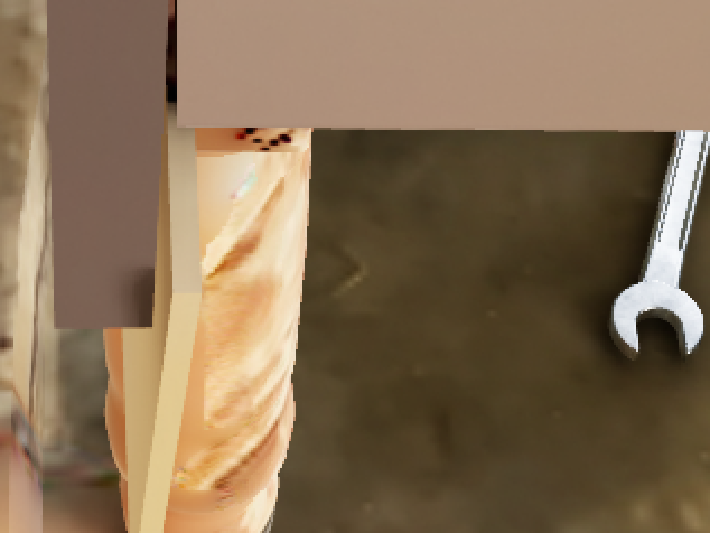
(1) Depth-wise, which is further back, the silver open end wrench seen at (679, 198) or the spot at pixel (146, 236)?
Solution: The silver open end wrench seen at (679, 198).
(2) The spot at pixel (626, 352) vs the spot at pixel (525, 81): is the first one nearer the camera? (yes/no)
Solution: No.
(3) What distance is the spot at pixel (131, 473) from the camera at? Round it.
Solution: 14 inches.
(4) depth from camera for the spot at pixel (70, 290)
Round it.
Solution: 10 inches.
